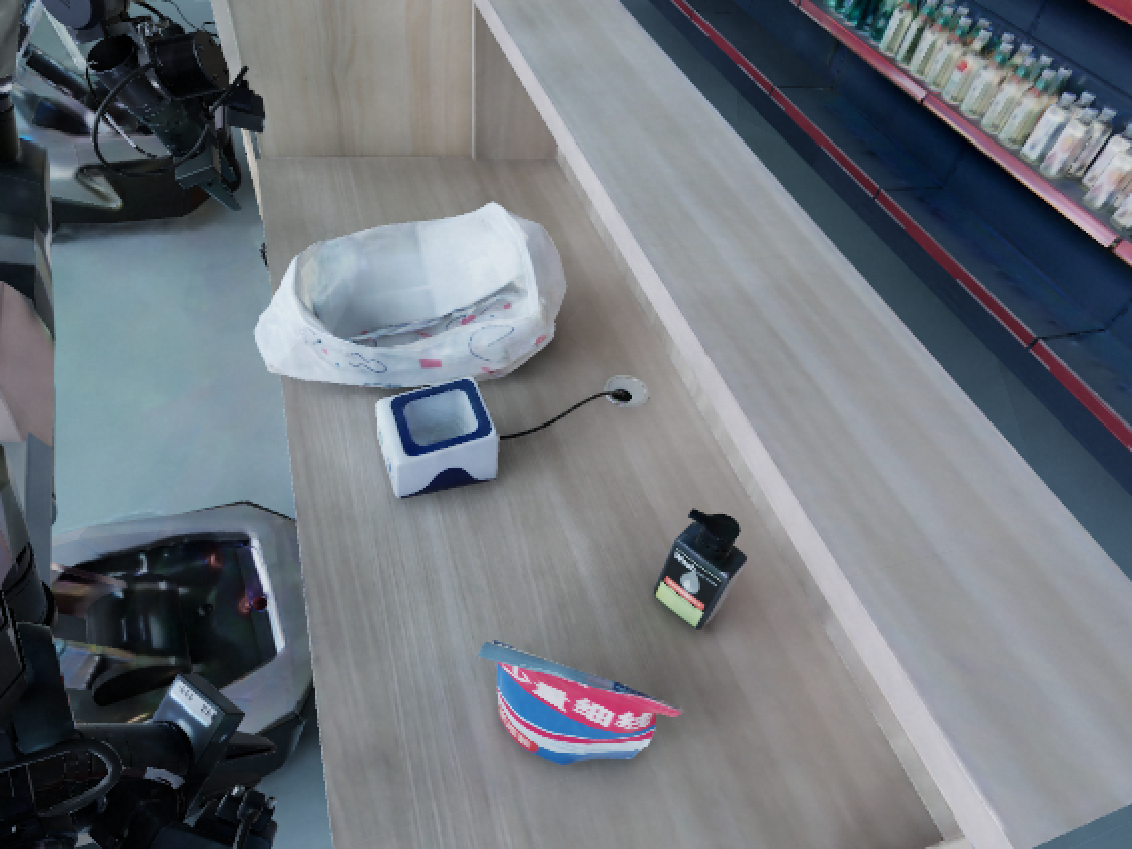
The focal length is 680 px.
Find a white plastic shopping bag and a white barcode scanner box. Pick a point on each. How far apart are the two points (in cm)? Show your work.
White plastic shopping bag: pixel (416, 336), depth ~ 87.4 cm
White barcode scanner box: pixel (438, 430), depth ~ 70.1 cm
Difference in the image plane ~ 15.8 cm
Depth difference = 87.4 - 70.1 = 17.3 cm
Distance = sqrt(difference in the image plane**2 + depth difference**2) = sqrt(15.8**2 + 17.3**2) = 23.4 cm
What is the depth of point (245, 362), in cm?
181.2
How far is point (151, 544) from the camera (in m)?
1.20
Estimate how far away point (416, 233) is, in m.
0.90
